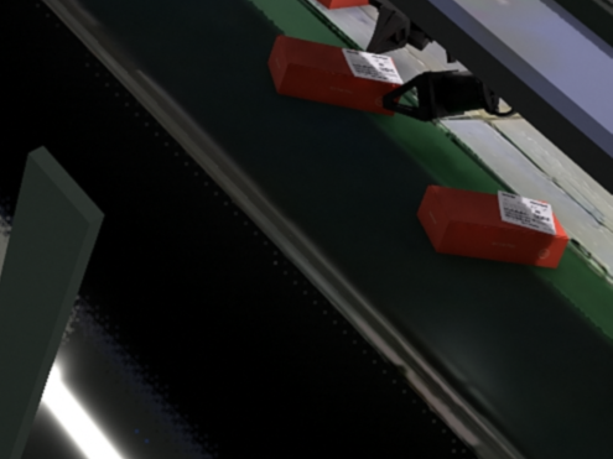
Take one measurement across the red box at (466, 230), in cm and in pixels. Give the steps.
Physical span ≈ 19.9 cm
Opposite edges: (417, 212), (557, 264)
Span in the image = √((557 - 417)² + (264 - 212)²) = 149 px
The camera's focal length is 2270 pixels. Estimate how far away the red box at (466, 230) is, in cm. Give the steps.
Distance = focal length · physical span / span in the image = 2270 · 19.9 / 149 = 303.2 cm
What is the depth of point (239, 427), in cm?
250.1
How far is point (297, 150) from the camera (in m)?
3.120
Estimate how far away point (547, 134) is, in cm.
252.7
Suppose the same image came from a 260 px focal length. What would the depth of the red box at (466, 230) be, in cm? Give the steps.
Distance = focal length · physical span / span in the image = 260 · 19.9 / 149 = 34.7 cm
